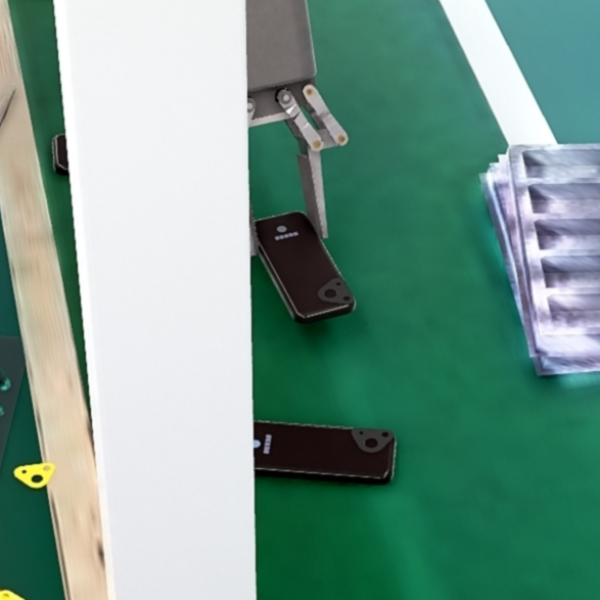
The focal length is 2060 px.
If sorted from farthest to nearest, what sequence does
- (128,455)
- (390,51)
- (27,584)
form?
1. (390,51)
2. (27,584)
3. (128,455)

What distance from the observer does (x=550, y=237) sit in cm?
156.0

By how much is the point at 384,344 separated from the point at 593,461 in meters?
0.183

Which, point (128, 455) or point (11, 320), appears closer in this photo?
point (128, 455)

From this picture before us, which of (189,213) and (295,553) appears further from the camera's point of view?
(295,553)

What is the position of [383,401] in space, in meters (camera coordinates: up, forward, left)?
(-0.072, 1.457, -0.059)

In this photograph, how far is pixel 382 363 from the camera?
4.874 feet

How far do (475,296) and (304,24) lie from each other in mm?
241

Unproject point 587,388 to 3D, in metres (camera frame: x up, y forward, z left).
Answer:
(-0.063, 1.466, -0.205)

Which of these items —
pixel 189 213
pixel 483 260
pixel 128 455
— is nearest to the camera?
pixel 189 213

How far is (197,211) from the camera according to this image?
1.850ft

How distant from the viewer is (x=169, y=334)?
592 millimetres

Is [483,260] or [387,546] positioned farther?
[483,260]

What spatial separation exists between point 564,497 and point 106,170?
0.886 meters

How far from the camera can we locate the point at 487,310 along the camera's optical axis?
1529mm

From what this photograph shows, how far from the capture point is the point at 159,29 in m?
0.522

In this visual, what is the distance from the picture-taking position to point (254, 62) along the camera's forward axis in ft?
4.869

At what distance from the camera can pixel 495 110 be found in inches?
67.35

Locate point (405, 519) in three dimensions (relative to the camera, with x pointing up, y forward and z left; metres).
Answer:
(-0.147, 1.372, -0.070)

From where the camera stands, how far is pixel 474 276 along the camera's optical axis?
155.8 centimetres

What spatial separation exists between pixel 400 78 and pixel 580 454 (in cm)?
45.8

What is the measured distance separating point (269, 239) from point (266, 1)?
0.582ft

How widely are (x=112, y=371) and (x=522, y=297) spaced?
939 millimetres
